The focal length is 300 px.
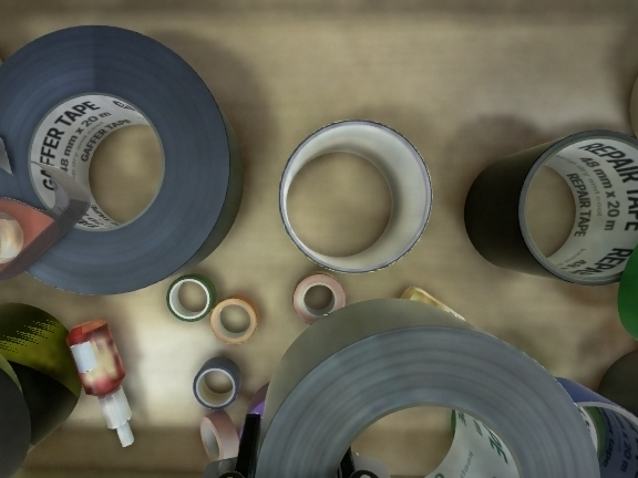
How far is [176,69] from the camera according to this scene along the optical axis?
16.2 cm

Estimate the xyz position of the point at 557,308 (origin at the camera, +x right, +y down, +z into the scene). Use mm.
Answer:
(174, 52, 243)

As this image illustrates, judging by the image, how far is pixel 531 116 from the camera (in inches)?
9.23

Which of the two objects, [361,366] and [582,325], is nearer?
[361,366]

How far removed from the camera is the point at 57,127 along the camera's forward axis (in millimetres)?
167

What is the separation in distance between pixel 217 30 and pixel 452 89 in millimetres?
176

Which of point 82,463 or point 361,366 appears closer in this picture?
point 361,366

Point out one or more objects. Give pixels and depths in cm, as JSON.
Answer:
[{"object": "repair tape roll", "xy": [615, 225], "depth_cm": 21.1}, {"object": "large dark blue tape", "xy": [95, 85], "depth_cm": 15.8}, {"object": "large grey duct tape", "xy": [338, 360], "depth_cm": 11.7}, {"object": "small blue tape", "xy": [212, 402], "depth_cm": 20.9}]

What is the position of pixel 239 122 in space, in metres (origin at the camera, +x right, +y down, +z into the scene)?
(-0.060, -0.086, 0.215)

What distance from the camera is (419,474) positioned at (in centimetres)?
23.9

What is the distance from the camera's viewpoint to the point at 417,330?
120mm

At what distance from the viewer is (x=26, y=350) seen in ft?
0.569

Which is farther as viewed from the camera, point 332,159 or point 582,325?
point 582,325

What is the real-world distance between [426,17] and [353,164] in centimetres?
11.7

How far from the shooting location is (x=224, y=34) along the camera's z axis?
0.694 ft

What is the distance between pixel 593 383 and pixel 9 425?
0.388m

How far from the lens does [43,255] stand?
0.159 metres

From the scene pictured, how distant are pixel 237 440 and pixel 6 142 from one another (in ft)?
0.764
